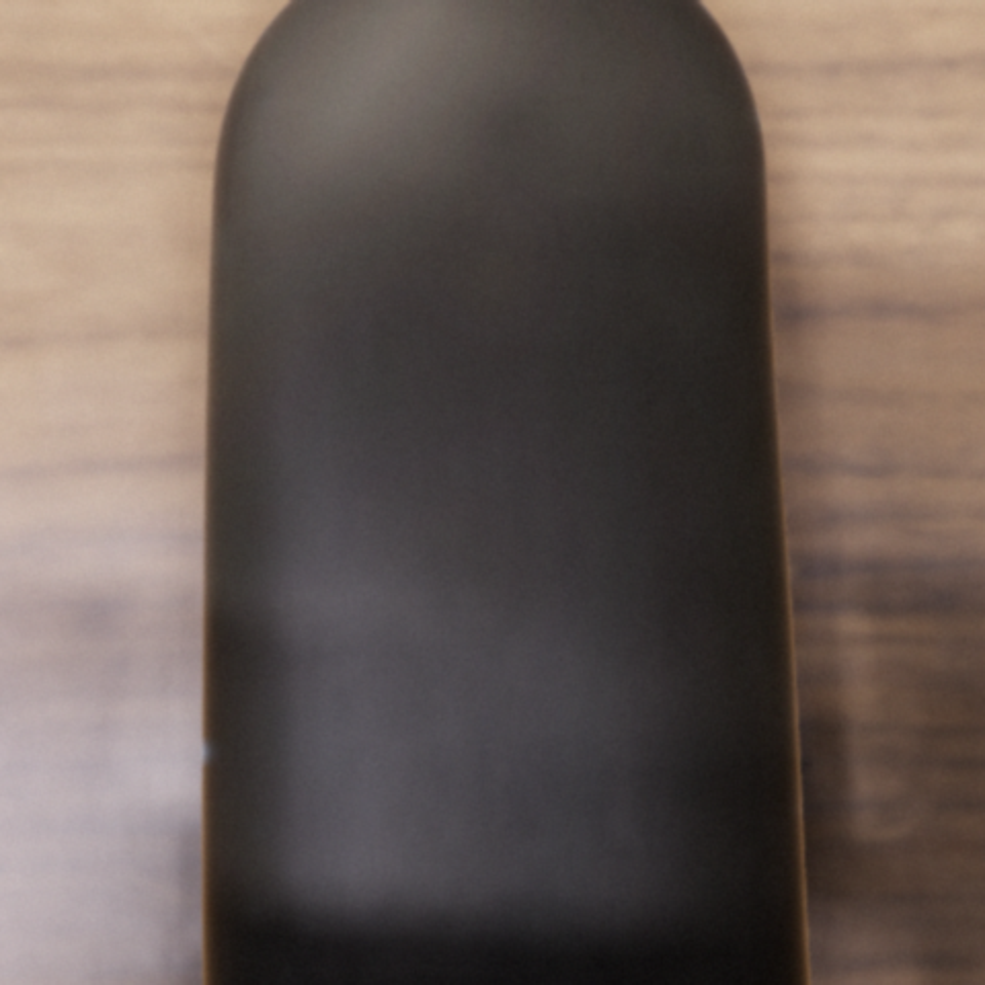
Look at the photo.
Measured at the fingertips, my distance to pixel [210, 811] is 0.04m.
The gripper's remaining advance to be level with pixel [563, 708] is 0.02m.
